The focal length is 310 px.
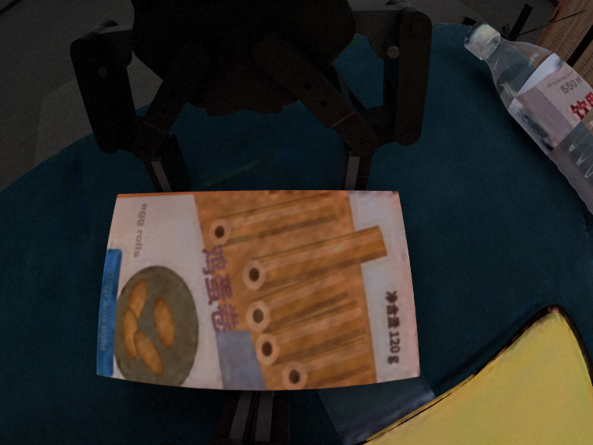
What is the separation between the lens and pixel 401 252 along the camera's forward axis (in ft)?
0.445

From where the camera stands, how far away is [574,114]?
145 mm

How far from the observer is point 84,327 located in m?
0.147

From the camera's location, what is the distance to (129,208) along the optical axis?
0.474 ft

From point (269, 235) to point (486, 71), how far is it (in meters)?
0.266

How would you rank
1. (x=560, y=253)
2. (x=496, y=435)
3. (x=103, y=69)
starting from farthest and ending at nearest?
(x=560, y=253)
(x=496, y=435)
(x=103, y=69)

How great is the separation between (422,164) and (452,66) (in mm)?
129

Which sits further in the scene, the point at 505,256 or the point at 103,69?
the point at 505,256

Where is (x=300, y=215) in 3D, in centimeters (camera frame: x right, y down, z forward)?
(0.2, -0.3, 14.3)

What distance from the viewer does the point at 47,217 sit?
174 millimetres

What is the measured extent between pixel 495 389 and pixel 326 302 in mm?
116

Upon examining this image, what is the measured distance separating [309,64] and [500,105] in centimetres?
21.9

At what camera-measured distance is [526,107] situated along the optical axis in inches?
6.91

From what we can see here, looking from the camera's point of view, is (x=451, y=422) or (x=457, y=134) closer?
(x=451, y=422)

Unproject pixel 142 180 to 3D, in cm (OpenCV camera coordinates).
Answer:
(-10.1, -2.8, 18.4)

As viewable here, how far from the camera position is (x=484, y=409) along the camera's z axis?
0.127 metres

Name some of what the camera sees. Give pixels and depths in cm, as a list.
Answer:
- clear water bottle [556, 90]: 15.1 cm

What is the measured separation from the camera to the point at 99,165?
190 millimetres
